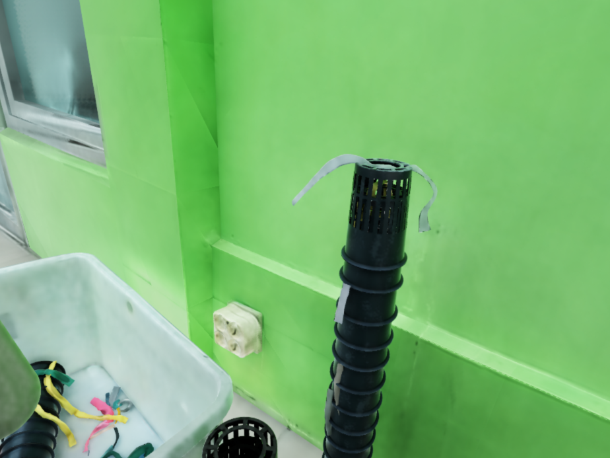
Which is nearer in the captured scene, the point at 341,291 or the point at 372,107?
the point at 341,291

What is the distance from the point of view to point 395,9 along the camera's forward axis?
0.46 meters

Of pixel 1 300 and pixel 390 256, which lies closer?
pixel 390 256

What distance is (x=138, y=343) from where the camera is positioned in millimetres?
681

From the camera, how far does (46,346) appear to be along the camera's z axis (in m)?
0.81

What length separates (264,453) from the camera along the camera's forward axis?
1.006 ft

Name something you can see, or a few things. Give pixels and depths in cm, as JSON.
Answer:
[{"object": "cream wall socket", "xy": [244, 323], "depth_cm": 70.5}, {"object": "yellow strip", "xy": [65, 406], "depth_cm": 74.7}]

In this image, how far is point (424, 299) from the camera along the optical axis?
0.54 metres

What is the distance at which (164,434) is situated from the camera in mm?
695

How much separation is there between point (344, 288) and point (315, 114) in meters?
0.28

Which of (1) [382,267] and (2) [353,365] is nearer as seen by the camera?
(1) [382,267]

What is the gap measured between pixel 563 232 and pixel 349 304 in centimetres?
26.1

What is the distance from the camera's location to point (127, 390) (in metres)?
0.79

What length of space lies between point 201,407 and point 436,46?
586 millimetres

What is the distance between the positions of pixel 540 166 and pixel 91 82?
0.96 metres

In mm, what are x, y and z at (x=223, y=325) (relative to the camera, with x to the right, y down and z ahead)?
(-160, 194, 750)

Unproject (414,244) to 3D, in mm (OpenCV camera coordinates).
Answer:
(160, 24, 530)

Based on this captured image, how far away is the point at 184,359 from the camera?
0.56m
